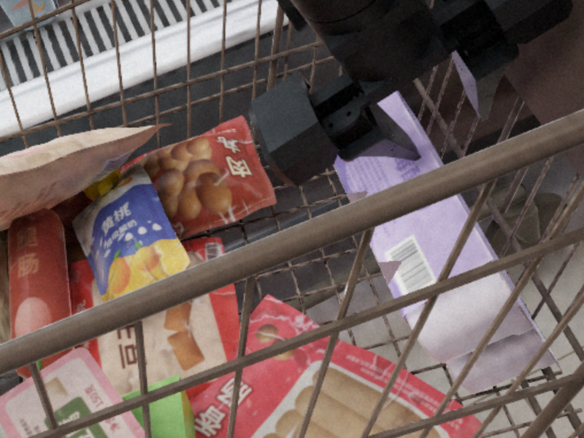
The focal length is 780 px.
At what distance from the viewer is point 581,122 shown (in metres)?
0.192

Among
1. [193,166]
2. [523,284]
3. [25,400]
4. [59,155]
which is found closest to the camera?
[523,284]

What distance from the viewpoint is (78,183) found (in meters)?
0.572

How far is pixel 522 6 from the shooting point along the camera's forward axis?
401 mm

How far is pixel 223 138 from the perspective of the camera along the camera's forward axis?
25.43 inches

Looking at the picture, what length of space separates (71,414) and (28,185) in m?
0.156

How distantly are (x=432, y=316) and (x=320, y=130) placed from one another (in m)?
0.129

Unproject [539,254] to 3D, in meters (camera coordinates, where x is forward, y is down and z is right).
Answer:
(0.236, 0.011, 0.075)

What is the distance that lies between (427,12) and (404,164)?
5.06 inches

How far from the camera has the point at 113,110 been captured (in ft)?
2.557

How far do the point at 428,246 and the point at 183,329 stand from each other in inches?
7.51

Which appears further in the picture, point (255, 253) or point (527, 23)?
point (527, 23)

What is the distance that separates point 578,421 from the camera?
51.7cm

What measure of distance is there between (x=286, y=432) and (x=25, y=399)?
0.165m

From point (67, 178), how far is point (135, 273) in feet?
0.271

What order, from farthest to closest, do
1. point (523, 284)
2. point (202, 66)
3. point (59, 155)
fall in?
point (202, 66) → point (59, 155) → point (523, 284)

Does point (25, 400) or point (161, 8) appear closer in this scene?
point (25, 400)

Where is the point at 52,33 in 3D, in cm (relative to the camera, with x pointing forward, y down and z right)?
(81.9, -19.3, -25.0)

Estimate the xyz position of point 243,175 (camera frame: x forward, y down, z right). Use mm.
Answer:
(620, -35, -39)

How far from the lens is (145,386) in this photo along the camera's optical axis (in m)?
0.256

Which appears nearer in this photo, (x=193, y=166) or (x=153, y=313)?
(x=153, y=313)

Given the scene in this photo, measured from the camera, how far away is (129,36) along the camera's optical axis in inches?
31.84

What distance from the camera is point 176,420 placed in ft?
1.559
